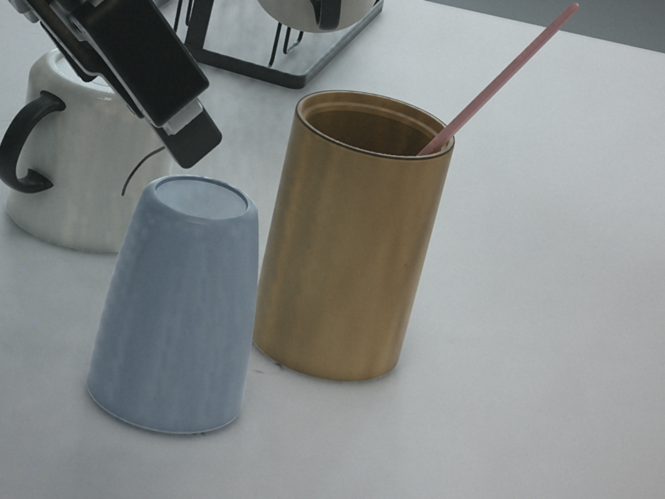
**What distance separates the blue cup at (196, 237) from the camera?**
92.0 cm

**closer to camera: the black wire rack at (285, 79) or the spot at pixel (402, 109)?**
the spot at pixel (402, 109)

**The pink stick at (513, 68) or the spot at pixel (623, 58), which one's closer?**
the pink stick at (513, 68)

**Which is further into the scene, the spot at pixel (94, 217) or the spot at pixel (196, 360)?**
the spot at pixel (94, 217)

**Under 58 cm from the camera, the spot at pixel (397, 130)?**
no

